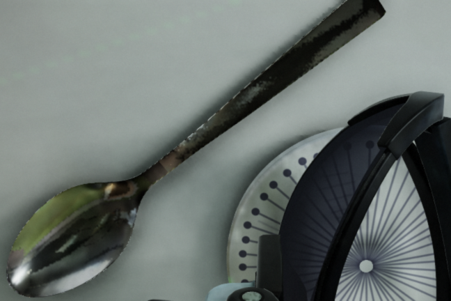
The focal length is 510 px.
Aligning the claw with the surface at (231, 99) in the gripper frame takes 5 cm to the left and 5 cm up.
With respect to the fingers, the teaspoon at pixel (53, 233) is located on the left.
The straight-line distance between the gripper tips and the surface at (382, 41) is 7 cm.
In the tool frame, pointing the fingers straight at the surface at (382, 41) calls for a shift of 1 cm to the right and 7 cm up.
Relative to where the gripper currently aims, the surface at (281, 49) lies 3 cm to the left and 6 cm up.
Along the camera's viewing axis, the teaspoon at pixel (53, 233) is 19 cm out.
